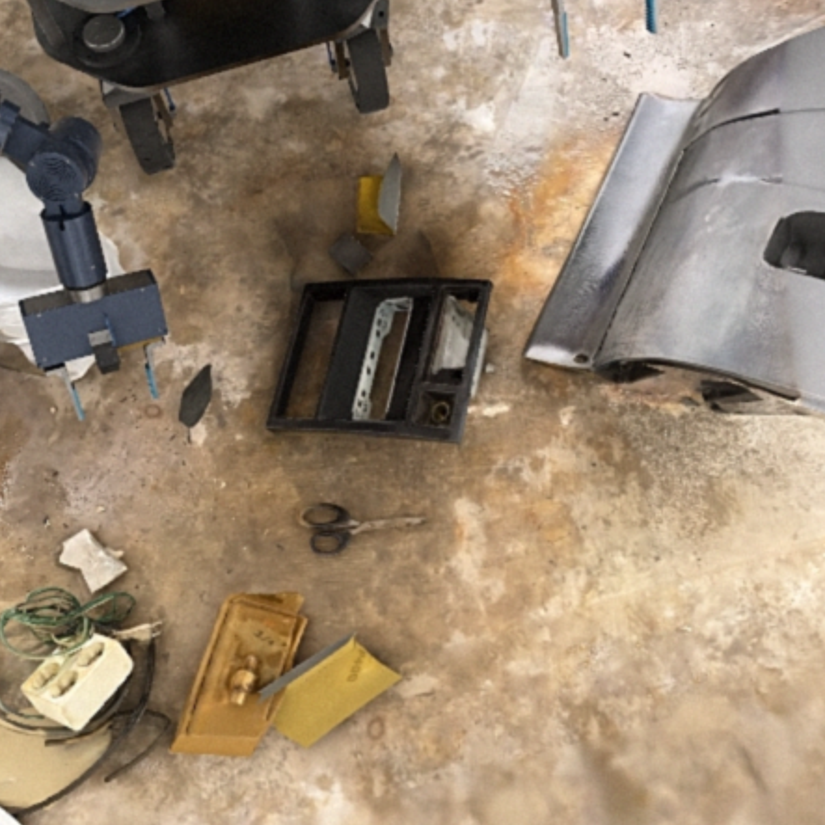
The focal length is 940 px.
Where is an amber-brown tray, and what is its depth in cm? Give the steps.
Position in the image: (231, 673)
Edges: (215, 753), (269, 594)
Apparent size = √((269 - 215)² + (753 - 594)²) = 168 px
Physical size ≈ 20.7 cm
Distance = focal length · physical size / apparent size = 940 · 20.7 / 168 = 115.8 cm
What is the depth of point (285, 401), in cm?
132.4
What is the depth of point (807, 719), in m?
1.118
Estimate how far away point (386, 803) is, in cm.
113.8
